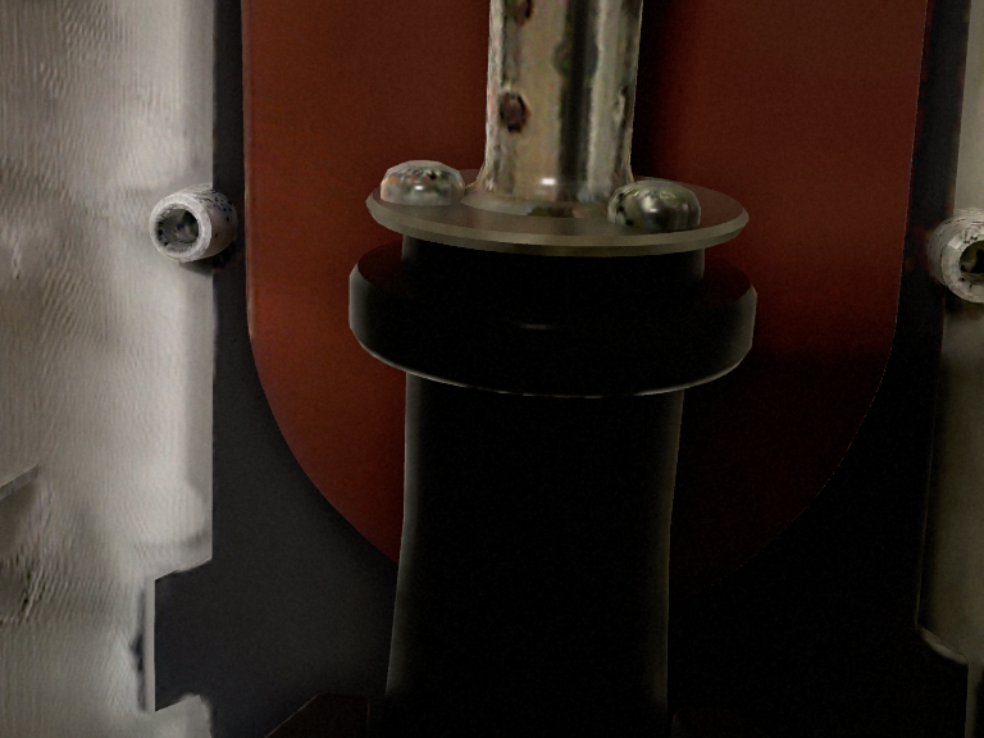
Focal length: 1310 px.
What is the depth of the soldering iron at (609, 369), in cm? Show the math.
Actual size ≈ 2.0 cm
Opposite edges: (401, 369), (732, 369)
Size in pixels = 732 - 401 = 331 px
Depth = focal length · actual size / size in pixels = 1310 · 2.0 / 331 = 7.9 cm
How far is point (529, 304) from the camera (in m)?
0.08
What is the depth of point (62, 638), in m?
0.12
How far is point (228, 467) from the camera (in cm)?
13.1
